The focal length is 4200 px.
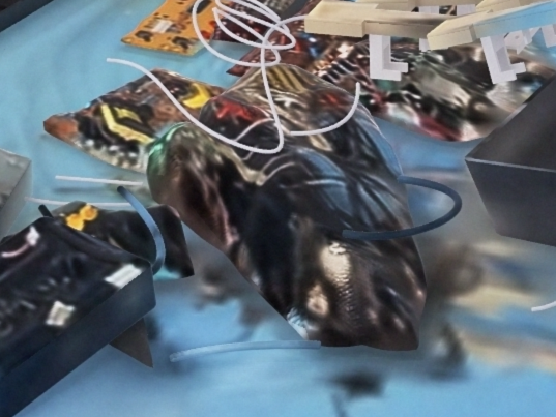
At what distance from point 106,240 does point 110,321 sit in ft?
0.34

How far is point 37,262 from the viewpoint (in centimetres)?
202.7

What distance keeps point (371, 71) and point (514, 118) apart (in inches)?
3.72

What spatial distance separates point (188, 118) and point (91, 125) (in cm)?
5.2

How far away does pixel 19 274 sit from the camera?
2019 mm

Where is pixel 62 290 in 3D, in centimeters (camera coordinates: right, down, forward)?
(-10.3, 3.9, 200.4)

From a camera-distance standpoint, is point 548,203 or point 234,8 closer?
point 548,203

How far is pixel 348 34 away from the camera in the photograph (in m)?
2.20

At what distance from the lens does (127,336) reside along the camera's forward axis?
6.614 ft

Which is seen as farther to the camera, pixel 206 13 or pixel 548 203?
pixel 206 13

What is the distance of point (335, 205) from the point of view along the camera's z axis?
2.12 meters

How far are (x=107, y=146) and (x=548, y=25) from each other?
0.24 meters

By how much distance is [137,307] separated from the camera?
2.02 metres

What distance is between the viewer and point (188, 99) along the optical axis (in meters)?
2.25

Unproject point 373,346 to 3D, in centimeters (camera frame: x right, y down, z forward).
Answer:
(4.6, 6.6, 201.6)

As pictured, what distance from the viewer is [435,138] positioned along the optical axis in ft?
7.29
